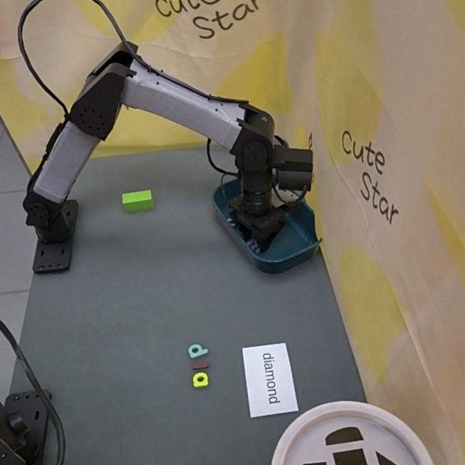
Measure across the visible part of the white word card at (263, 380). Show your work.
Actual size ≈ 8.0 cm
Edge pixels: (246, 382), (292, 377)
Size in pixels = √((292 − 246)² + (382 − 377)²) = 46 px
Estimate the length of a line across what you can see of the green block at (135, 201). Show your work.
Actual size ≈ 6.6 cm
Edge pixels: (122, 203), (152, 199)
Size in pixels = √((152 − 122)² + (203 − 199)²) = 30 px
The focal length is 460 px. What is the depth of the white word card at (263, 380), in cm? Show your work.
Depth = focal length × actual size ÷ size in pixels = 460 × 8.0 ÷ 46 = 80.0 cm
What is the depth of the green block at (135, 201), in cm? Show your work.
Depth = focal length × actual size ÷ size in pixels = 460 × 6.6 ÷ 30 = 101.2 cm
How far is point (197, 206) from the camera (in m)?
1.053
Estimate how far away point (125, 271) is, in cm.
94.0
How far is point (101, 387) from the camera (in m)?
0.790
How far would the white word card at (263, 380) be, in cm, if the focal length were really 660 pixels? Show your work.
Depth = focal length × actual size ÷ size in pixels = 660 × 8.0 ÷ 46 = 114.8 cm
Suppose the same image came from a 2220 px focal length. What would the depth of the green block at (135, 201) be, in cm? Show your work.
Depth = focal length × actual size ÷ size in pixels = 2220 × 6.6 ÷ 30 = 488.4 cm
